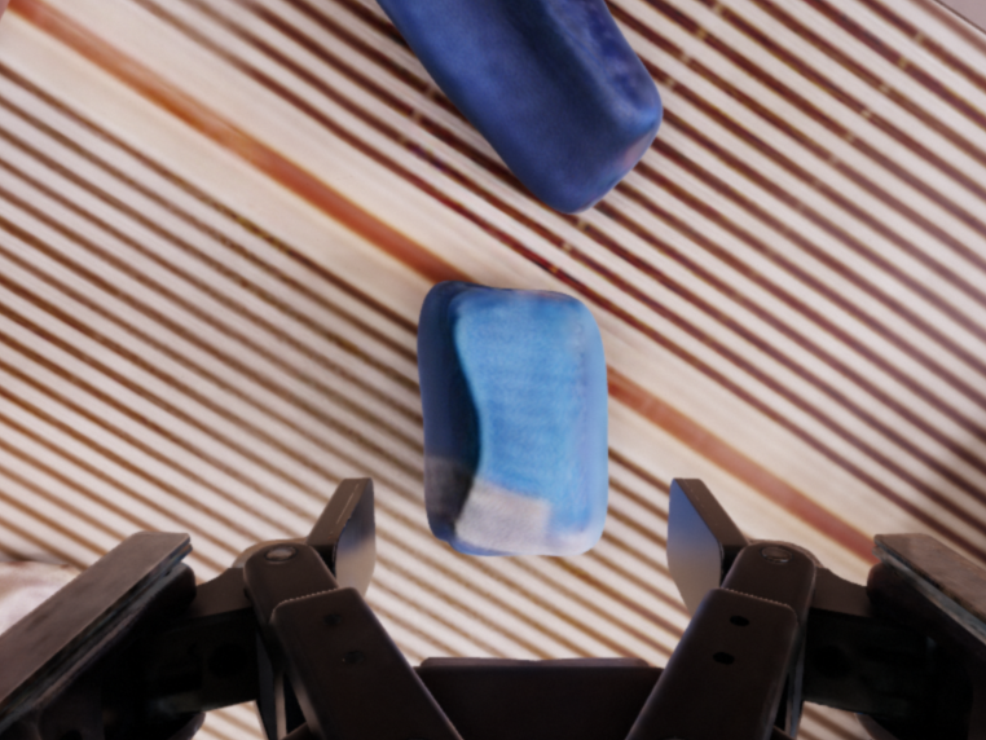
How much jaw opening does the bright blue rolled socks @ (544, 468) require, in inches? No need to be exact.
Probably around 2 in.
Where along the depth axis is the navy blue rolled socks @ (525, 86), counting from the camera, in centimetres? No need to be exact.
Depth: 18 cm.
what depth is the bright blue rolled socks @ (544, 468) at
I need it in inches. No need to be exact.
8 in, roughly.
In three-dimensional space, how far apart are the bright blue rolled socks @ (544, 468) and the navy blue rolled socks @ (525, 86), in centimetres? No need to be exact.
They're about 10 cm apart.
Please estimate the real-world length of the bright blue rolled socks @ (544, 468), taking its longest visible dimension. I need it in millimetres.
75 mm end to end.
